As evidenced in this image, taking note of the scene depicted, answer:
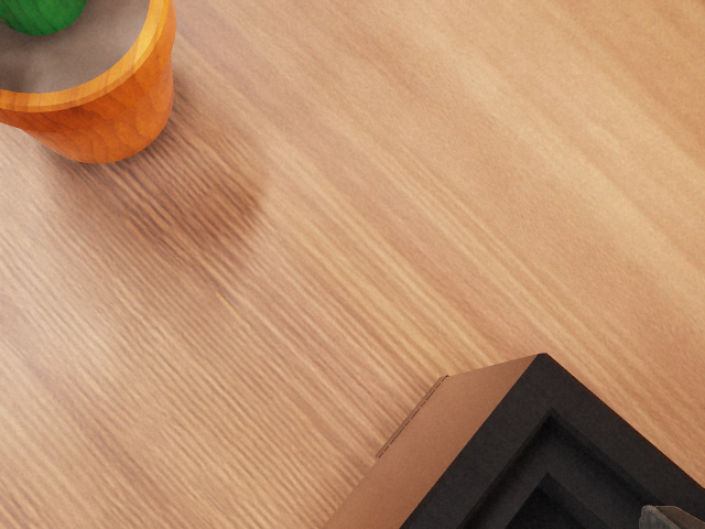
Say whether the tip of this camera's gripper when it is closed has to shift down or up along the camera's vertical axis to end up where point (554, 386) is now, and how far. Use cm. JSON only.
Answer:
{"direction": "up", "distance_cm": 1.8}

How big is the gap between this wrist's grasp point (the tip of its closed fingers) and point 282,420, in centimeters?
11.6

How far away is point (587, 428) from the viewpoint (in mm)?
126

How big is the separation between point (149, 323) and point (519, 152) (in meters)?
0.124

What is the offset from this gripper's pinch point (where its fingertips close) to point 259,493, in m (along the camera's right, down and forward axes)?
(-0.021, 0.025, 0.111)

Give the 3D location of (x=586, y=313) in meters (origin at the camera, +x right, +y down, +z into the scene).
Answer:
(0.071, 0.015, 0.225)

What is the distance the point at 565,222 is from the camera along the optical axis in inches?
9.06

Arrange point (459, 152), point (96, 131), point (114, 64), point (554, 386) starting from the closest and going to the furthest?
point (554, 386), point (114, 64), point (96, 131), point (459, 152)

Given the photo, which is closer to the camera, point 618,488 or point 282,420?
point 618,488

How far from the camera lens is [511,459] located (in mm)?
124

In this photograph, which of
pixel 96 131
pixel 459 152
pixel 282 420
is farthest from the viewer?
pixel 459 152

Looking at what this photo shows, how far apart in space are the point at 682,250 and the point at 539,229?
46mm

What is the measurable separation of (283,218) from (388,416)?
0.066m

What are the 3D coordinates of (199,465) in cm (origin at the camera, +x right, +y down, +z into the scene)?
(-4.3, 5.6, 20.7)

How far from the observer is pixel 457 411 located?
153mm

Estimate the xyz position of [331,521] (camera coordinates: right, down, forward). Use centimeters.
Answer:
(-0.5, 6.6, 18.9)

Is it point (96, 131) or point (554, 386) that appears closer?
point (554, 386)

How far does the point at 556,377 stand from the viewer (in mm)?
128

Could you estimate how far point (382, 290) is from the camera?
0.221 metres

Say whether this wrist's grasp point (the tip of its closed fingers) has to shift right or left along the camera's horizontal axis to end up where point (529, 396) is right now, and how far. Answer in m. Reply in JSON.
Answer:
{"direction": "right", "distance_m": 0.035}

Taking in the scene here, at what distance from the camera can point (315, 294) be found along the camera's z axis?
21.9cm

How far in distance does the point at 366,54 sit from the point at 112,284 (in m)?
0.106

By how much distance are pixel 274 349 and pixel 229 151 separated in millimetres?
62

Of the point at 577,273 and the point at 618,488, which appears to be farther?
the point at 577,273

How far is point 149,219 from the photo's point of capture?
21.9 centimetres

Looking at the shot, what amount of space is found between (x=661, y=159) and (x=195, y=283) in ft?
0.497

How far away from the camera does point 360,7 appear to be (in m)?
0.239
